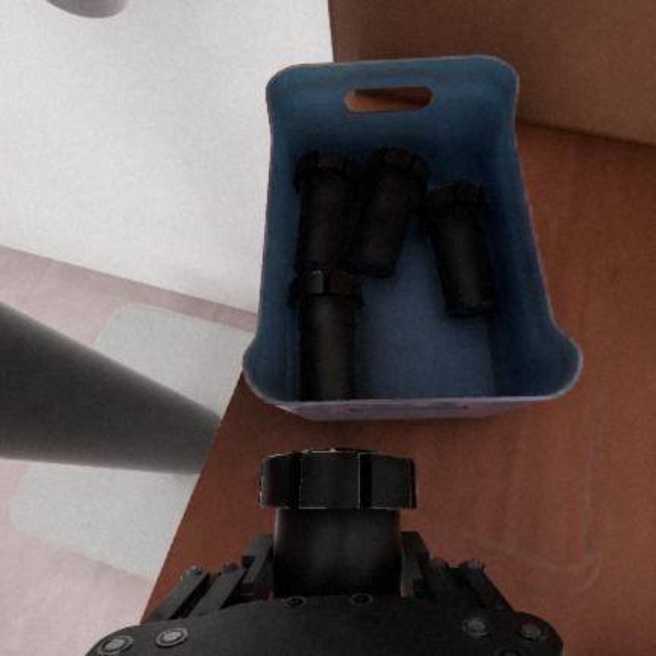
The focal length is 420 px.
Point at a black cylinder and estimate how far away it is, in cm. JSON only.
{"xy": [380, 202], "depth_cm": 31.6}
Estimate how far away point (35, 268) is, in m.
1.25
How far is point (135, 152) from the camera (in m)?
0.63
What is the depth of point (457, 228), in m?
0.30
